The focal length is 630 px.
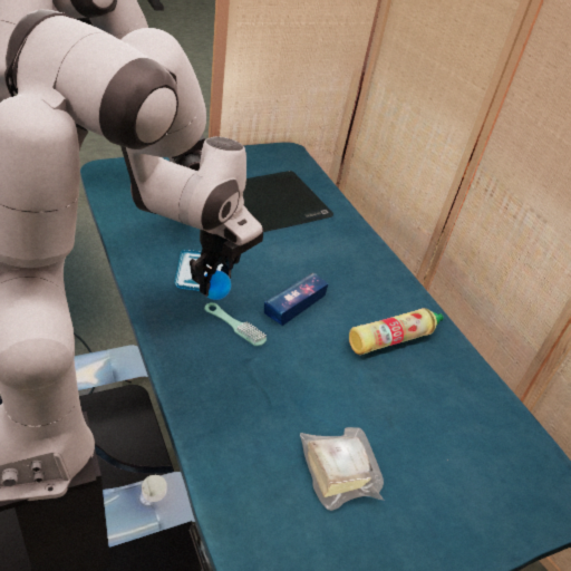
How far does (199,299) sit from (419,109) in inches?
35.72

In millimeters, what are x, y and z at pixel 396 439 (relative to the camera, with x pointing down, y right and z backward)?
(293, 211, -1202)

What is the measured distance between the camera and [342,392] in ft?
4.180

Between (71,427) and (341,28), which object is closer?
(71,427)

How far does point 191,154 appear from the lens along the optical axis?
1.547 metres

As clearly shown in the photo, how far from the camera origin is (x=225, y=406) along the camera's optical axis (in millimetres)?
1209

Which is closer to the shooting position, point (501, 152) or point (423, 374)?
point (423, 374)

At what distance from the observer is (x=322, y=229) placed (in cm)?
169.3

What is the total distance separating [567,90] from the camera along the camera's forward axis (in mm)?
1417

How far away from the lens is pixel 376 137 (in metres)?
2.036

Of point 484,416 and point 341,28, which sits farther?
point 341,28

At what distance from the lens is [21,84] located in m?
0.721

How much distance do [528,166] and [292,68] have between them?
752 mm

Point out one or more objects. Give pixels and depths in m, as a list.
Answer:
- dark blue long box [312,292]: 1.432 m
- blue ball [222,284]: 1.325 m
- yellow bottle [359,335]: 1.324 m
- mint green brush [257,338]: 1.349 m
- clear plastic food package [348,460]: 1.106 m

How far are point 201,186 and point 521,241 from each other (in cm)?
91.4

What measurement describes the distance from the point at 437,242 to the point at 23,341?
1397 millimetres

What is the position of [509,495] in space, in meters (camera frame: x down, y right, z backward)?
(0.379, 0.403, -1.141)

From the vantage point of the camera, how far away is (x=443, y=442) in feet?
3.977
